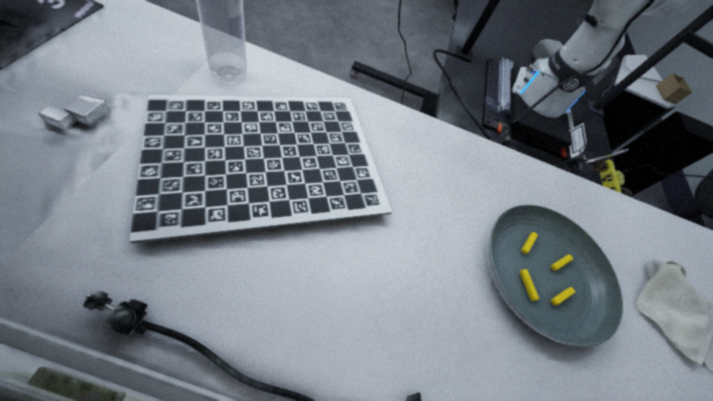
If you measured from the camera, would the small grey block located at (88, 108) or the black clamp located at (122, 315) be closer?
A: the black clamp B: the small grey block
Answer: A
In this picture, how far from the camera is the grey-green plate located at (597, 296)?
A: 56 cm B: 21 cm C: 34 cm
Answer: A
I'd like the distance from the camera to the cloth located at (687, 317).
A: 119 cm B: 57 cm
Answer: B
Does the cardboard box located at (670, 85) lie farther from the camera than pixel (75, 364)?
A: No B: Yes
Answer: B
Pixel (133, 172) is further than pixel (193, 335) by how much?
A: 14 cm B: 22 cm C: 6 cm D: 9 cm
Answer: D
